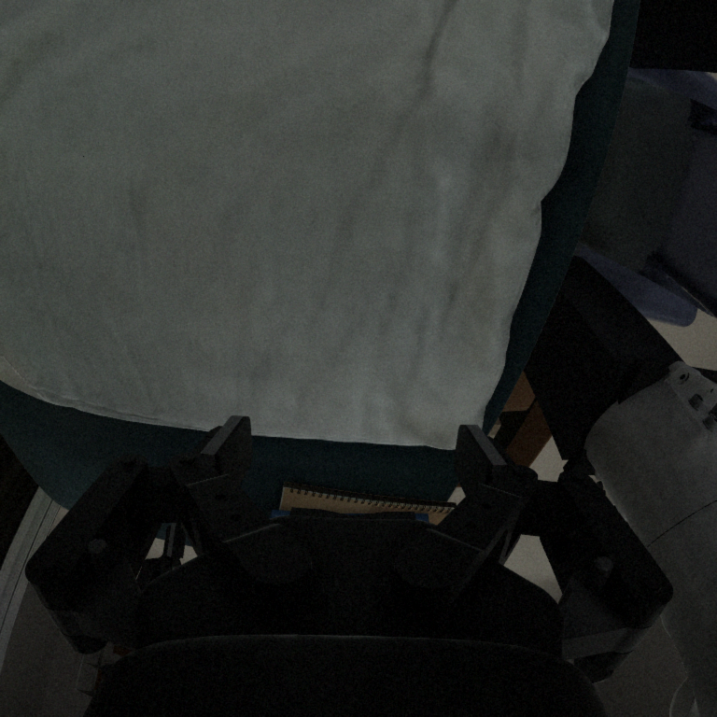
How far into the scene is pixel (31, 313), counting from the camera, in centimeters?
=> Approx. 26.2 centimeters
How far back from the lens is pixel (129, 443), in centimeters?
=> Approx. 38.0 centimeters
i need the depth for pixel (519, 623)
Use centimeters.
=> Approx. 5.0 centimeters
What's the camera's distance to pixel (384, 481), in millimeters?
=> Approx. 398 millimeters
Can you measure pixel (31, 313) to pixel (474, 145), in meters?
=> Approx. 0.406 meters
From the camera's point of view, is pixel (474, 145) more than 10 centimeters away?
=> Yes
